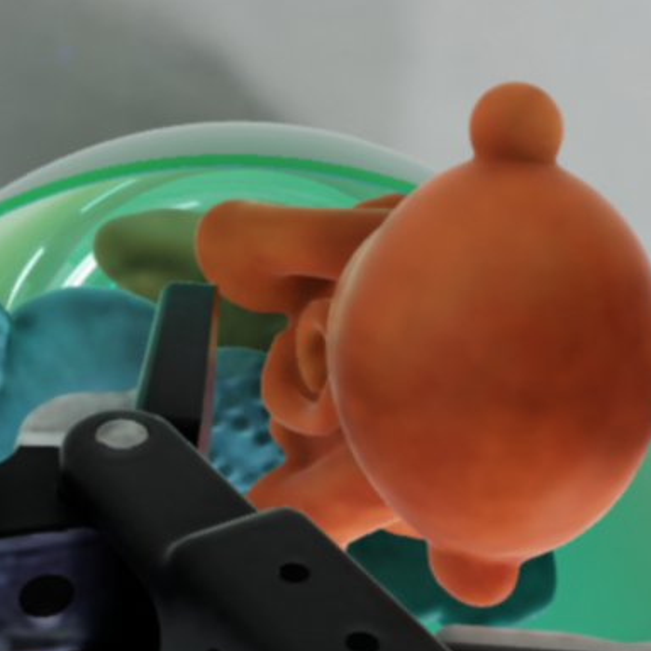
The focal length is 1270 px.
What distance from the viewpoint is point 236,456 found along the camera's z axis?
0.215m

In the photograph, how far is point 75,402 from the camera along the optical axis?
135 millimetres

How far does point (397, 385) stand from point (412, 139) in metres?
0.123

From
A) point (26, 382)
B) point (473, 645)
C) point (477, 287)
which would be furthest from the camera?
point (26, 382)

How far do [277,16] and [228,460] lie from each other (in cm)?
8.9

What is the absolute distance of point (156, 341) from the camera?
0.144m

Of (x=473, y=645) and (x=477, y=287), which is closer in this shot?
(x=473, y=645)

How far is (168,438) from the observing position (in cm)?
12.0

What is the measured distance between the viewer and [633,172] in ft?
0.864

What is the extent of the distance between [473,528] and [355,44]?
5.07 inches

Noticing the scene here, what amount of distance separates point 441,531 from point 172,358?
0.038 meters

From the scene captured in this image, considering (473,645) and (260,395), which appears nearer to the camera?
(473,645)

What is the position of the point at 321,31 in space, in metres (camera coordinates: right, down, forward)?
(-0.001, -0.058, 0.247)

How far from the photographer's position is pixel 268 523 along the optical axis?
0.334ft

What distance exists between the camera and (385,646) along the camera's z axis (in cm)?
9.0

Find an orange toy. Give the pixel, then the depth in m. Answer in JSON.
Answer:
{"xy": [458, 434], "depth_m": 0.141}

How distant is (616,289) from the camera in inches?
5.46

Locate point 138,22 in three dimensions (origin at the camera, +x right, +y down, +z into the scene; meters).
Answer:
(-0.037, -0.060, 0.245)
